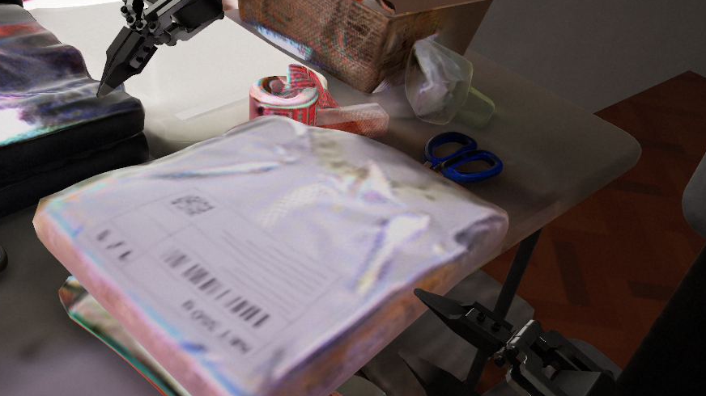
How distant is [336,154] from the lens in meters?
0.503

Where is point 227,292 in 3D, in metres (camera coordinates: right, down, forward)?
(-0.076, 0.057, 0.369)

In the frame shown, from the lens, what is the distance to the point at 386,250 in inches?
16.24

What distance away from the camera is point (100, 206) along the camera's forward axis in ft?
1.335

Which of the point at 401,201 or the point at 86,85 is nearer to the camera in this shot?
the point at 401,201

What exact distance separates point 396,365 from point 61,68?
3.079 ft

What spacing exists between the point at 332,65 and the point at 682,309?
0.516 metres

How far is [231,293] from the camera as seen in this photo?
368 mm

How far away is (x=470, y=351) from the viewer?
1384 mm

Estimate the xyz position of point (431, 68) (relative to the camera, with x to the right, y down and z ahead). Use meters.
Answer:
(0.095, -0.157, 0.726)

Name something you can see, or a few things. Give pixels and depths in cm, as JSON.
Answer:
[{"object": "blue scissors", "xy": [474, 177], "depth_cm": 65.9}]

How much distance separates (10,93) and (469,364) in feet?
3.537

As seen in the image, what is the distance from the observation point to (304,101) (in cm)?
60.5

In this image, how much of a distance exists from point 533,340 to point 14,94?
0.543m

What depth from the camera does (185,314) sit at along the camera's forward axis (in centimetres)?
35.2

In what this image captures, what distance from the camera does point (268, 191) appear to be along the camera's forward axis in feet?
1.478

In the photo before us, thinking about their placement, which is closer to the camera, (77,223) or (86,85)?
(77,223)

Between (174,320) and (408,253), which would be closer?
(174,320)
